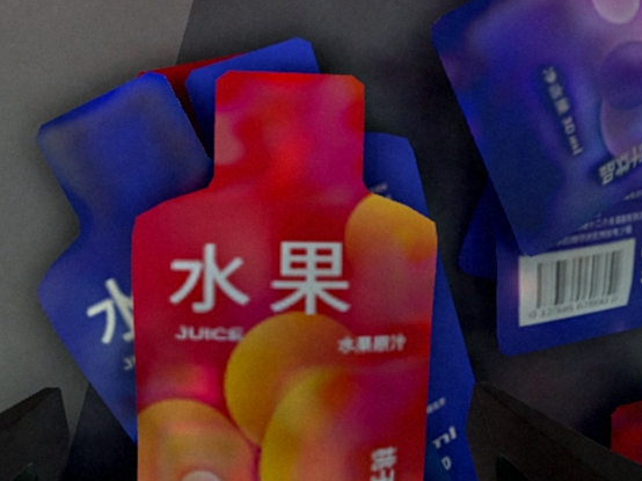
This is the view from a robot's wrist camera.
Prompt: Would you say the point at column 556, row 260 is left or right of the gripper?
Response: right

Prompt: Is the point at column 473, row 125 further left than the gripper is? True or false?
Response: false

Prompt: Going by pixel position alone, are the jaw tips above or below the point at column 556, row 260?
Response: below

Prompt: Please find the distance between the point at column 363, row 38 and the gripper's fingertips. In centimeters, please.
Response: 9.6 cm

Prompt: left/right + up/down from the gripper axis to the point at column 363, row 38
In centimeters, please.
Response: 2.6 cm right; 7.1 cm up

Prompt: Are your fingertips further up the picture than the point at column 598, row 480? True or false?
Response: true

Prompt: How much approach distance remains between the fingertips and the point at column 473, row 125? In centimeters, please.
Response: 3.8 cm

